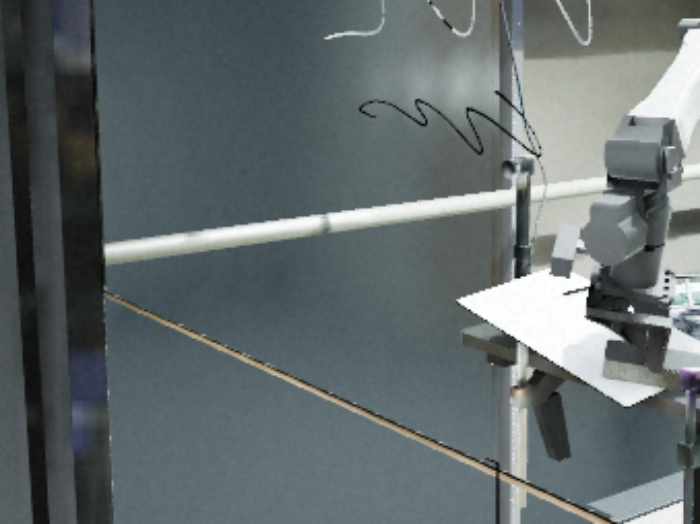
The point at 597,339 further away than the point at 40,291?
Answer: No
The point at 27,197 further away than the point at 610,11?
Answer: No
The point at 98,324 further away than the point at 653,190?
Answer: Yes
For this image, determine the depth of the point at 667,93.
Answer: 1.42 m
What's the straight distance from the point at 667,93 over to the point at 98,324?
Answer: 0.97 m
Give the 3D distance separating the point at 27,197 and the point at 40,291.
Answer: 0.15 m
